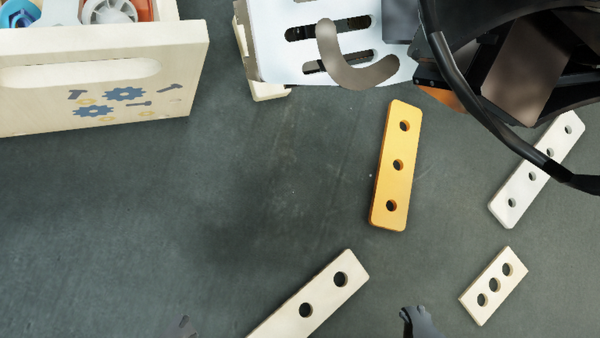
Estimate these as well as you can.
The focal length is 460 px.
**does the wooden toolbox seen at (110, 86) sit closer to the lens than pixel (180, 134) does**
Yes

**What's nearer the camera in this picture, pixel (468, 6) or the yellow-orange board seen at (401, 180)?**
Pixel (468, 6)

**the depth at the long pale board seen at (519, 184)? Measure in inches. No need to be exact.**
About 17 in

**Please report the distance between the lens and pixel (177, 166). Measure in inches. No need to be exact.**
About 13 in

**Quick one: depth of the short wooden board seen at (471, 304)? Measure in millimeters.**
About 383 mm

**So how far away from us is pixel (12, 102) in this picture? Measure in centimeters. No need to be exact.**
About 25 cm

